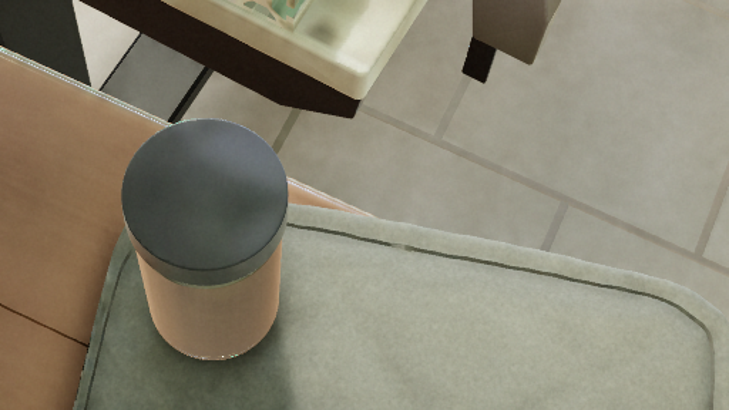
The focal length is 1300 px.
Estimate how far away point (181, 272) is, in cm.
33.9
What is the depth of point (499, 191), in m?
1.432
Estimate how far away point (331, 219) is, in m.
0.443
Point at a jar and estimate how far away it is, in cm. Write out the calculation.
Pixel: (201, 221)
Endpoints: (129, 239), (281, 239)
Size in the image = 281 − 129 = 152 px
Physical size ≈ 4.0 cm
Distance from the camera = focal length × physical size ÷ size in the image = 1300 × 4.0 ÷ 152 = 34.2 cm
